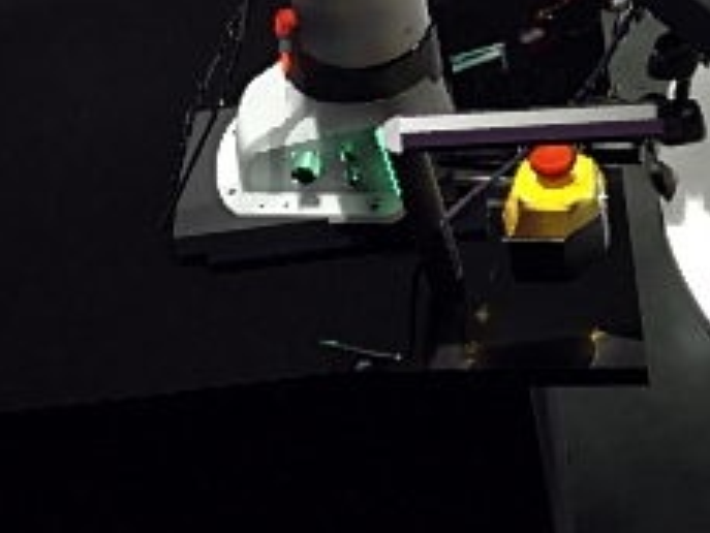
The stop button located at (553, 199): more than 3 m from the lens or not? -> no
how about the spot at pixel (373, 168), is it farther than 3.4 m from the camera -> no
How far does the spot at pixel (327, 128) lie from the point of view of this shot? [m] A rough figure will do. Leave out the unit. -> 1.8
